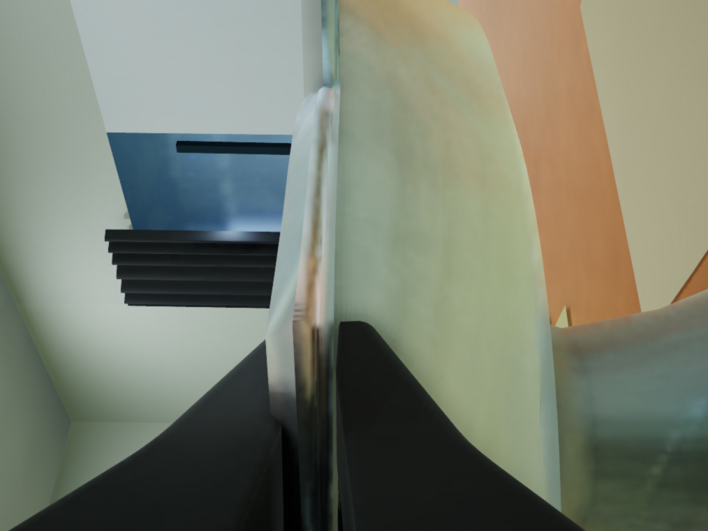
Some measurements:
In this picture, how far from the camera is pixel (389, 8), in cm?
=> Approximately 13.0 centimetres.
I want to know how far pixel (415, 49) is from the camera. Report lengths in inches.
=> Approximately 4.9 inches.
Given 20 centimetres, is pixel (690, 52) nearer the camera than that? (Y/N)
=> N.
